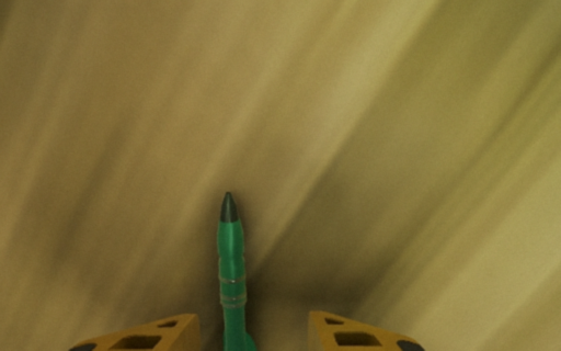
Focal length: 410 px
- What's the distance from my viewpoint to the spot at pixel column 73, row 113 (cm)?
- 12.4 cm
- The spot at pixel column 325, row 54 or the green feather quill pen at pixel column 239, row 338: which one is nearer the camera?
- the spot at pixel column 325, row 54
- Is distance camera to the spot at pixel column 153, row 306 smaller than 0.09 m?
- no
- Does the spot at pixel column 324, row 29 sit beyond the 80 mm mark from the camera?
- yes
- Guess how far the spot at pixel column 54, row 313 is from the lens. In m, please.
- 0.150 m
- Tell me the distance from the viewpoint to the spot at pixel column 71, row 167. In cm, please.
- 13.0 cm
